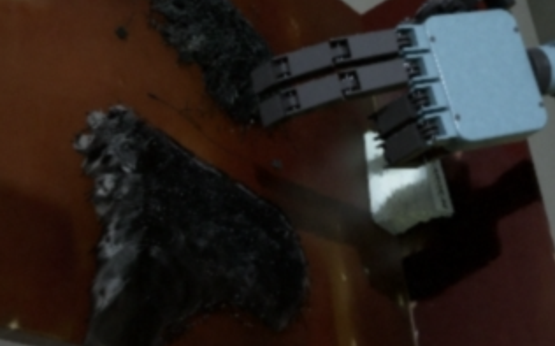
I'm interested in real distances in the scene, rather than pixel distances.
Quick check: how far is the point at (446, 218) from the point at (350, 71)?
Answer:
372 mm
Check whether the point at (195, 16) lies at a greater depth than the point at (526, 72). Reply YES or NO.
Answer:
YES
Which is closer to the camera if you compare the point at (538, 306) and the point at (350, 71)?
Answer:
The point at (350, 71)
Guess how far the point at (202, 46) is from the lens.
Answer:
866 mm
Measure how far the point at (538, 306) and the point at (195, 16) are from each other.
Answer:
449 mm
